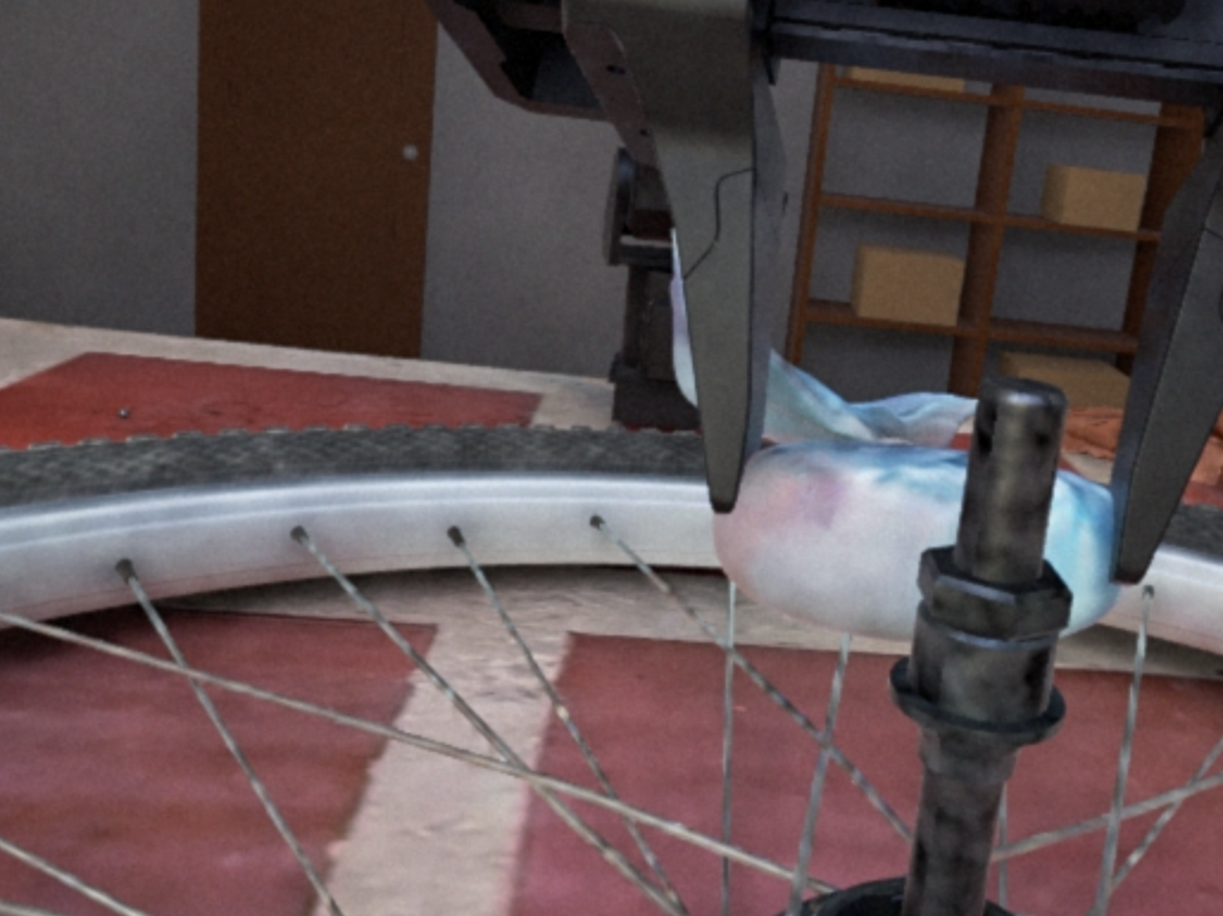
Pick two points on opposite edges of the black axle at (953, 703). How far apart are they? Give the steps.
Real size ~ 1.8 cm
Edges: (890, 699), (1065, 710)
Size in pixels = sqrt((1065 - 890)**2 + (710 - 699)**2) = 175 px
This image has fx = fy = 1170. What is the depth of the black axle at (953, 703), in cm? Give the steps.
Depth = focal length * real size / size in pixels = 1170 * 1.8 / 175 = 12.0 cm
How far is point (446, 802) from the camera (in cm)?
27.5
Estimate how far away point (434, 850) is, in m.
0.258
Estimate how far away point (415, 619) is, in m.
0.366
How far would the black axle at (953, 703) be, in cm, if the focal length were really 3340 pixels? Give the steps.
Depth = focal length * real size / size in pixels = 3340 * 1.8 / 175 = 34.4 cm
